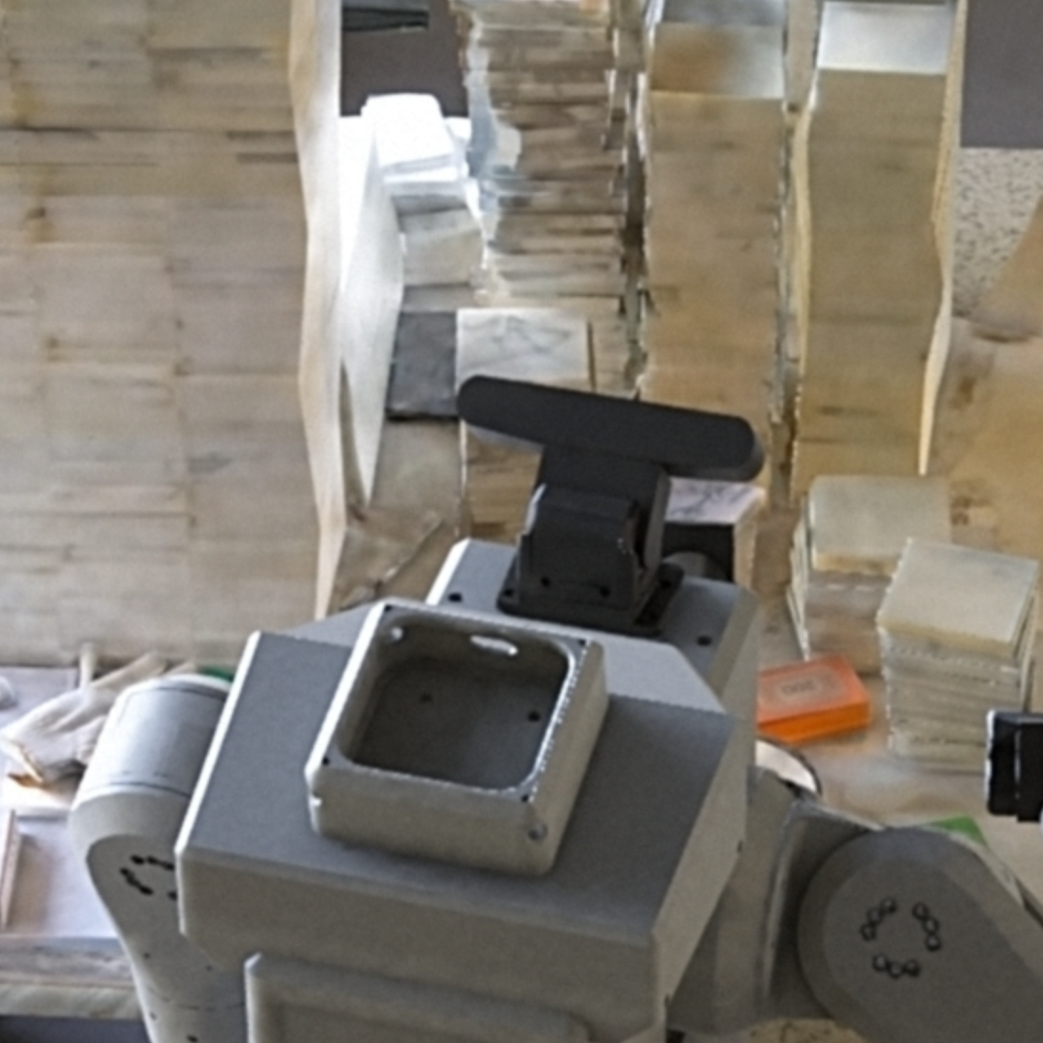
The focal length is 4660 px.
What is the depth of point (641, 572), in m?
2.648
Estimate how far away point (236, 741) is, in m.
2.456
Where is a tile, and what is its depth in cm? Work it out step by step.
Location: (861, 525)
Edge pixels: (811, 525), (951, 523)
Size in the image = √((951 − 811)² + (525 − 523)²) = 140 px
True size ≈ 10.8 cm
Distance = focal length × true size / size in the image = 4660 × 10.8 / 140 = 359.5 cm
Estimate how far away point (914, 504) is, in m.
3.607
